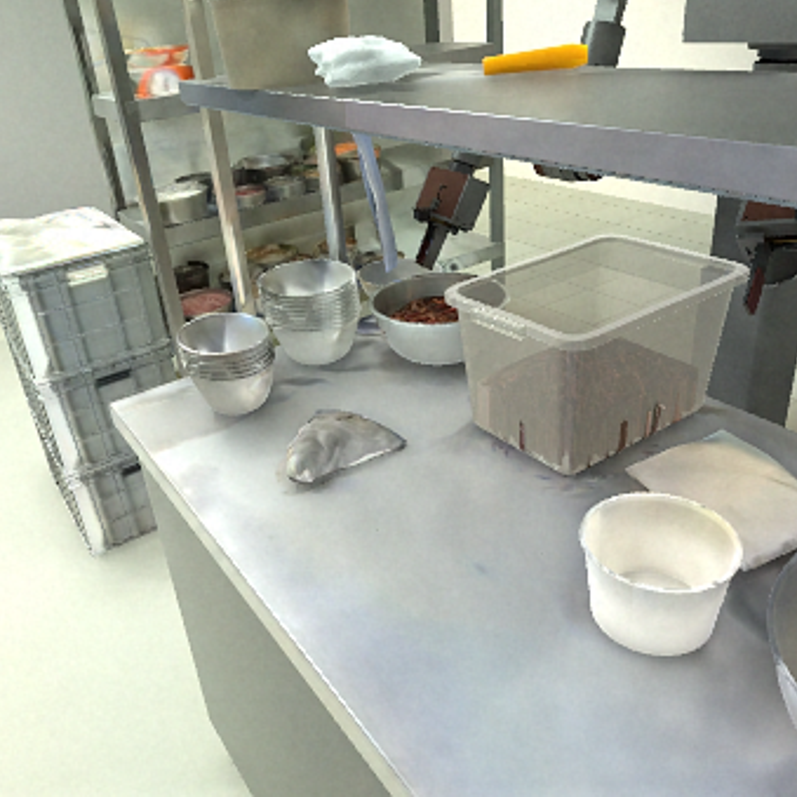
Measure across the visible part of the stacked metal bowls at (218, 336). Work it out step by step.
True size ≈ 14.2 cm
Edges: (176, 336), (268, 336)
Size in pixels = 268 − 176 = 92 px
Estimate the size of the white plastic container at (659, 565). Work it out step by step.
True size ≈ 15.7 cm
Edges: (619, 643), (680, 496)
Size in pixels = √((680 − 619)² + (643 − 496)²) = 159 px
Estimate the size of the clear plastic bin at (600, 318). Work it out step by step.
True size ≈ 34.6 cm
Edges: (470, 394), (728, 306)
Size in pixels = √((728 − 470)² + (394 − 306)²) = 273 px
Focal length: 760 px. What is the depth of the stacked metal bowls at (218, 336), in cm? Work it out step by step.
Distance from the camera = focal length × true size / size in pixels = 760 × 14.2 / 92 = 117.3 cm
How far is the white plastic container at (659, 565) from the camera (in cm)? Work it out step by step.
Distance from the camera = focal length × true size / size in pixels = 760 × 15.7 / 159 = 75.0 cm
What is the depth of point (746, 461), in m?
0.918
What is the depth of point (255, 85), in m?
0.909
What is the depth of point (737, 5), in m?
1.179
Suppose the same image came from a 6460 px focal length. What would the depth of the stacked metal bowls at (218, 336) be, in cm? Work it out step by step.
Distance from the camera = focal length × true size / size in pixels = 6460 × 14.2 / 92 = 997.1 cm
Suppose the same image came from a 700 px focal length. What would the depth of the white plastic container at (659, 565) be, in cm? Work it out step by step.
Distance from the camera = focal length × true size / size in pixels = 700 × 15.7 / 159 = 69.1 cm
